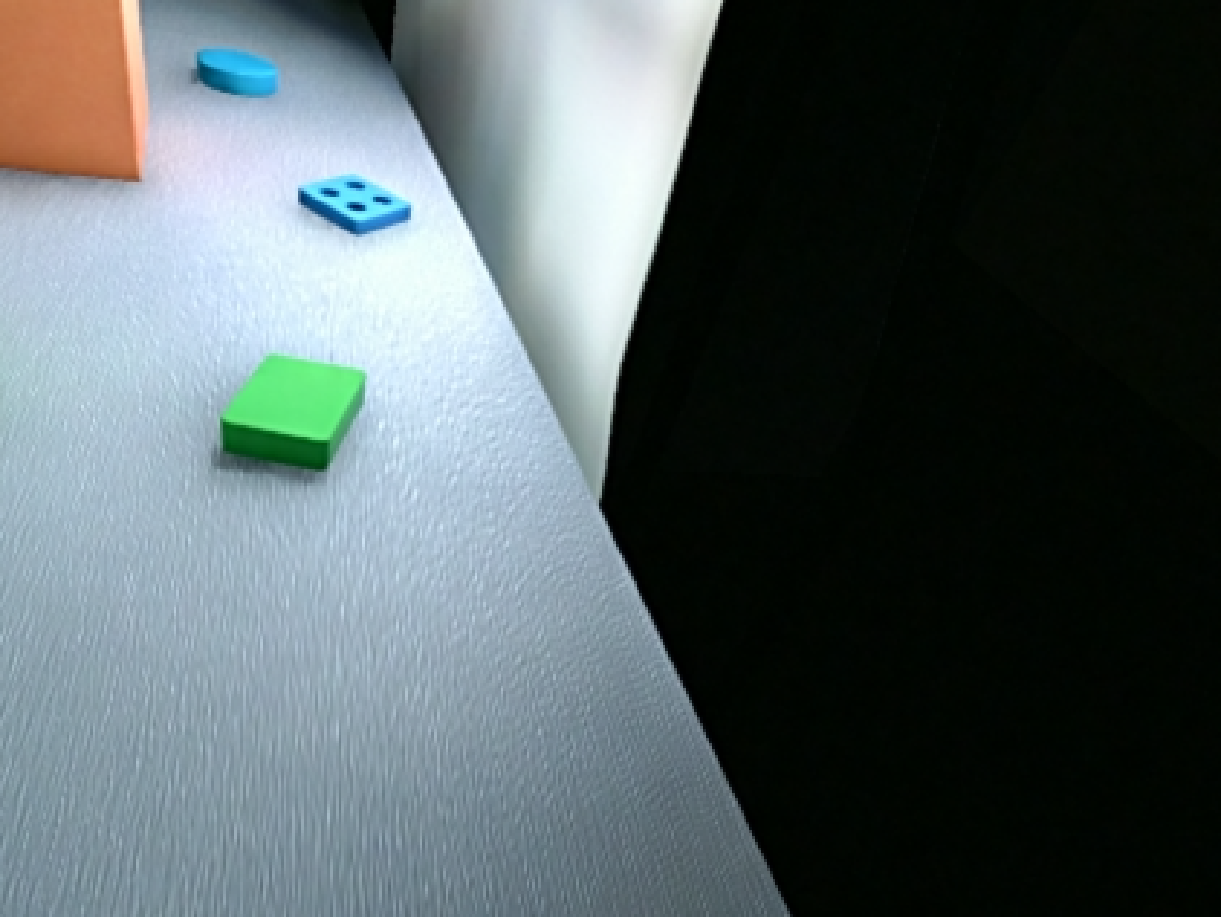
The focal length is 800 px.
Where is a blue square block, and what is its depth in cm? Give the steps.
Pixel: (351, 206)
Opposite edges: (310, 182), (396, 225)
Size in the image = √((396 - 310)² + (225 - 182)²) = 96 px
Real size ≈ 5.0 cm
Depth = focal length · real size / size in the image = 800 · 5.0 / 96 = 41.7 cm
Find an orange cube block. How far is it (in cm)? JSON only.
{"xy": [50, 36], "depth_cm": 35.2}
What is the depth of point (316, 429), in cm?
27.3
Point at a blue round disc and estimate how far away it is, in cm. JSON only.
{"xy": [247, 79], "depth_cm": 52.2}
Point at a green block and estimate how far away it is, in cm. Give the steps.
Pixel: (299, 403)
Opposite edges: (232, 400), (352, 422)
Size in the image = √((352 - 232)² + (422 - 400)²) = 122 px
Real size ≈ 4.1 cm
Depth = focal length · real size / size in the image = 800 · 4.1 / 122 = 26.9 cm
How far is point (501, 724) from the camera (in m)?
0.222
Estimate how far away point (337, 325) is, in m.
0.352
